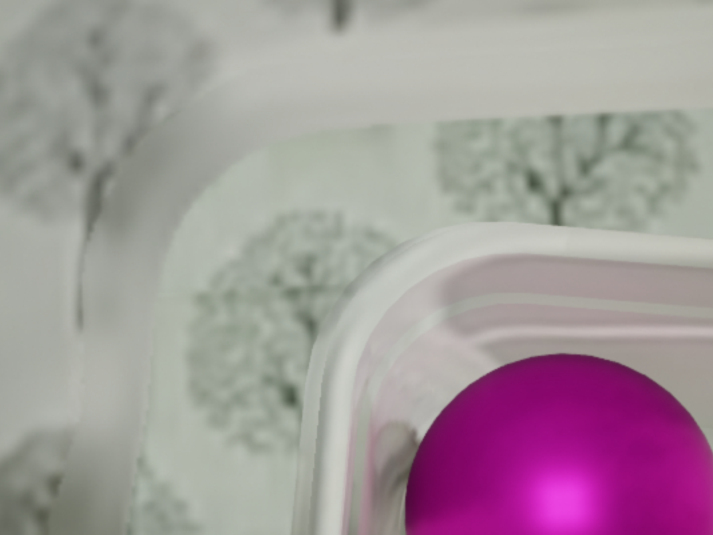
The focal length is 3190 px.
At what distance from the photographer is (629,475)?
1.738 feet

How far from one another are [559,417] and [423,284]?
33 millimetres

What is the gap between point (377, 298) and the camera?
1.716ft

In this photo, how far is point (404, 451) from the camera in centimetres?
56.7

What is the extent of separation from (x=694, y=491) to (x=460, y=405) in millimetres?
43

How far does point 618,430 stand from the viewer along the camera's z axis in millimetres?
533

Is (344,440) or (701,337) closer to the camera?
(344,440)

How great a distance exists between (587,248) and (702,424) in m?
0.068

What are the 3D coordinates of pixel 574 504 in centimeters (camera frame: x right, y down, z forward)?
(3.6, 3.9, 52.7)

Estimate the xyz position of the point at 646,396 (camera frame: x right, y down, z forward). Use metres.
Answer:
(0.049, 0.022, 0.542)

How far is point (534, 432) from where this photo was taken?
0.532 meters

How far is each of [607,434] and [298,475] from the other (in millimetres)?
53

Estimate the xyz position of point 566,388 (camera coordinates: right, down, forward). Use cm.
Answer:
(3.5, 2.0, 53.8)

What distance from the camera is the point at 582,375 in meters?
0.542

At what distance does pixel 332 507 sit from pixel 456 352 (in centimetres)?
5.3

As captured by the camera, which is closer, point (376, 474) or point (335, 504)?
point (335, 504)

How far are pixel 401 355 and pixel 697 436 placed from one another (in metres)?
0.053

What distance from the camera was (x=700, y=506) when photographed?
537 millimetres

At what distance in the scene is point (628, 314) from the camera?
1.782ft

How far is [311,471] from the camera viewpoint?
1.710 ft
